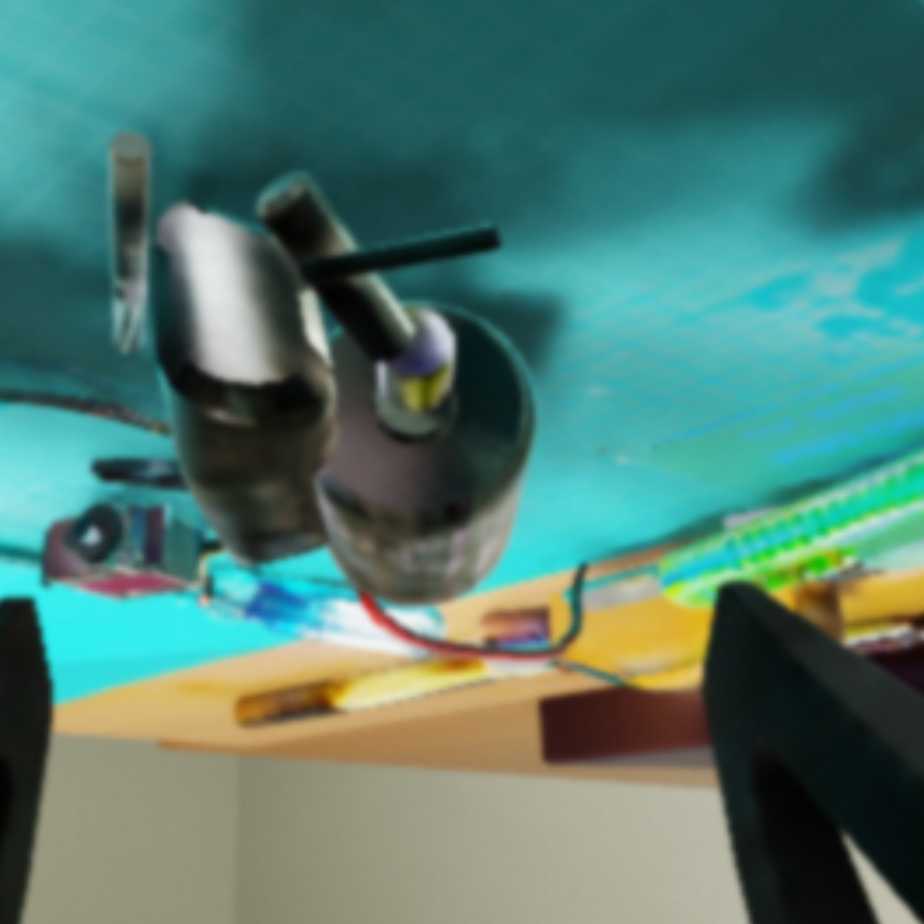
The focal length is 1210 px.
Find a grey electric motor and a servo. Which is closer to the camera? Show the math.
Grey electric motor: at (400, 481), depth ≈ 14.0 cm
Servo: at (120, 558), depth ≈ 22.1 cm
Depths: 14.0 < 22.1
Closer: grey electric motor
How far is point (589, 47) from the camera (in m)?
0.108
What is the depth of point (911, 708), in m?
0.085
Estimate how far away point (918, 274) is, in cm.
14.9
